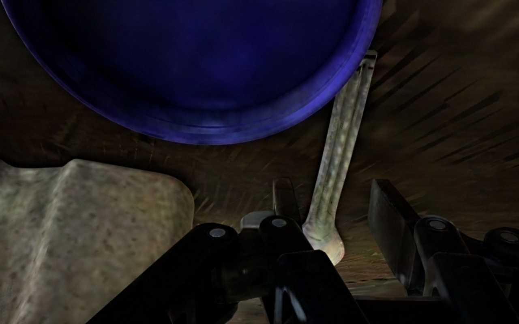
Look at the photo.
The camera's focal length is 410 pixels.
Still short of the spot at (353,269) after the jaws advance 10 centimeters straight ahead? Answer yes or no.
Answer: no
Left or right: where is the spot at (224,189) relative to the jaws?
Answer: left
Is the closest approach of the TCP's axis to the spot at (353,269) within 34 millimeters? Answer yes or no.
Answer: no
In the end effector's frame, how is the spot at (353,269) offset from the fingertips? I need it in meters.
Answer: right by 0.029 meters / down by 0.074 meters / forward by 0.058 meters
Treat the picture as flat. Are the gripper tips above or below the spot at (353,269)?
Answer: above
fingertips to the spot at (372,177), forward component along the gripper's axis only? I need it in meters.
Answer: 0.017 meters
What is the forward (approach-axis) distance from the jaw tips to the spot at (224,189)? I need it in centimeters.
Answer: 2.2 centimeters
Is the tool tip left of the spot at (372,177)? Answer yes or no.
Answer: yes
